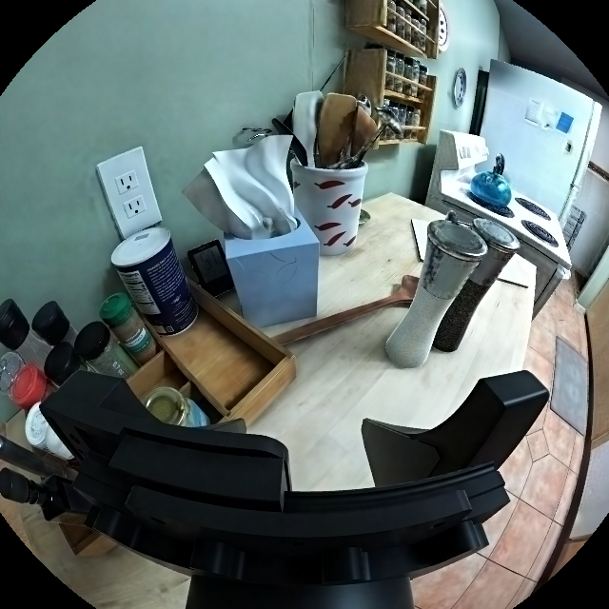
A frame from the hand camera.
1. The dark canister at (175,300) vs. the black kitchen utensil at (280,126) — which is nearer the gripper?
The dark canister is nearest.
2. How far does the arm still need to advance before the fingertips are even with the white tissue at (239,177)? (in inches)
7.4 in.
3. Still short of the point at (203,360) after the jaws advance 3 in straight ahead? (yes/no)
yes
4. how much do we translate the arm in the plane perpendicular to the gripper's axis to target the white tissue at (239,177)
(in inches)
Translate 2.9 in to the left and 6.2 in up.
5. Where do I need to move, side to side and up and down, to be pointing at the blue tissue box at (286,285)? (in inches)
0.9 in to the left and 0.8 in up in the gripper's own frame.
